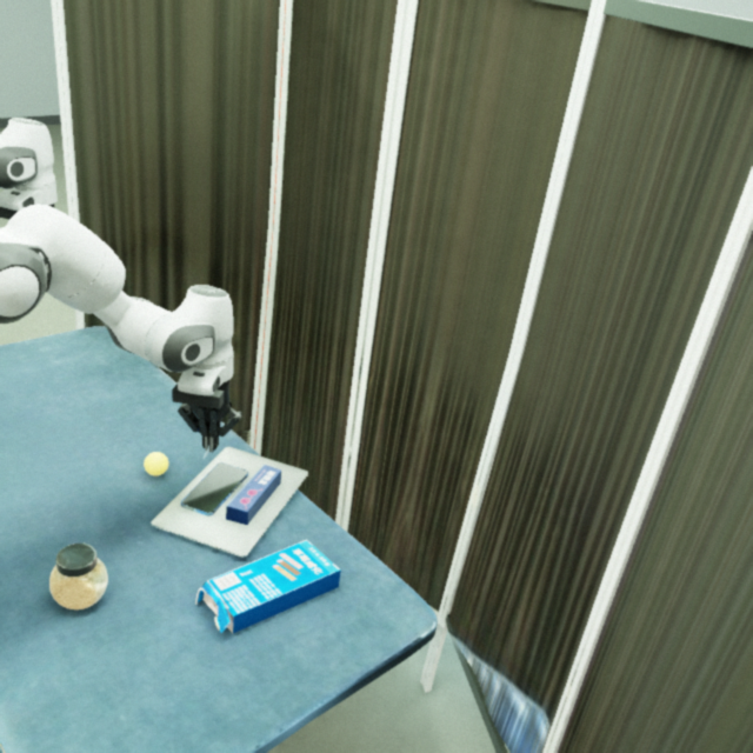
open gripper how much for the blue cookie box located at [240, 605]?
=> Somewhere near 0.11 meters.
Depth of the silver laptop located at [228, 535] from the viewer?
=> Maybe 1.49 meters.
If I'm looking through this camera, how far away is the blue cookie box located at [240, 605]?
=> Close to 1.30 meters.
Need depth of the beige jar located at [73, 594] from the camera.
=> It's roughly 1.28 meters from the lens.
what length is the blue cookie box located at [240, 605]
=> Around 0.23 meters long.
